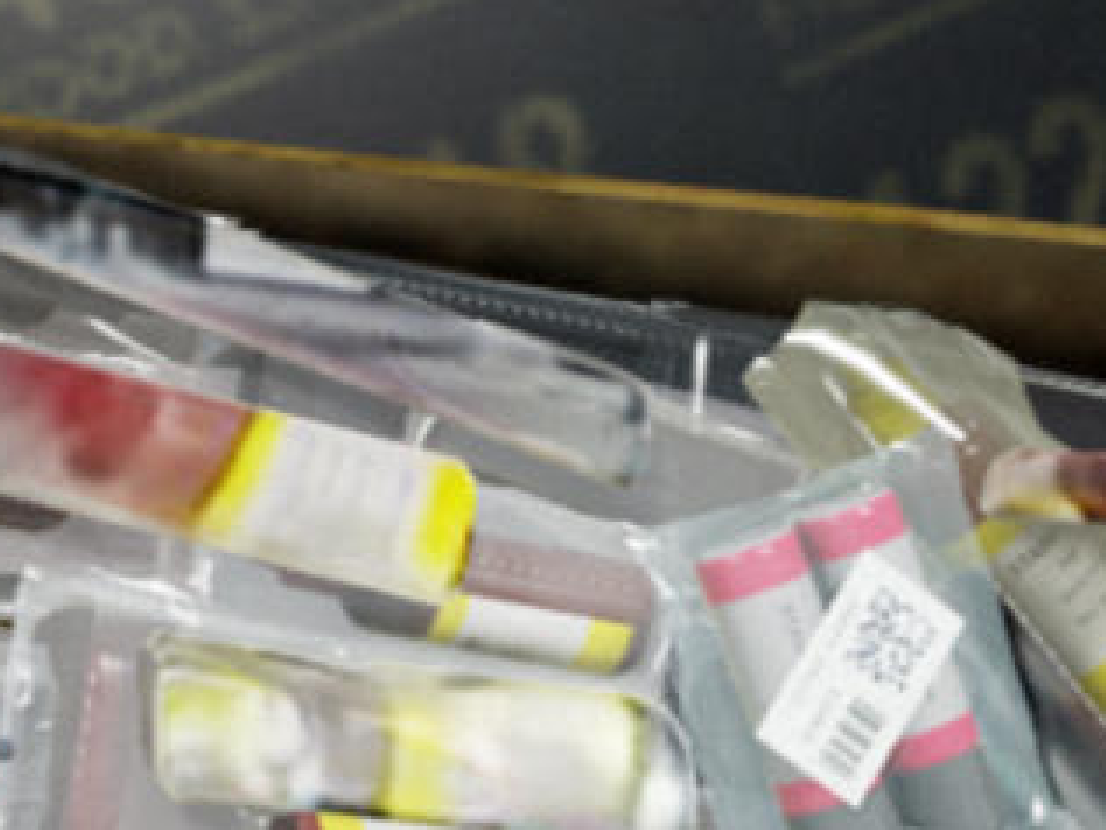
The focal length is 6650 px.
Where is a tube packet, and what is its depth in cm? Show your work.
Pixel: (418, 362)
Opposite edges: (294, 363), (331, 266)
Size in the image = √((331 - 294)² + (363 - 266)²) = 104 px
Real size ≈ 2.2 cm
Depth = focal length × real size / size in the image = 6650 × 2.2 / 104 = 140.7 cm
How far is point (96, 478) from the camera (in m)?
1.332
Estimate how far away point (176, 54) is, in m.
1.443
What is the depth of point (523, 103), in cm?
147.0
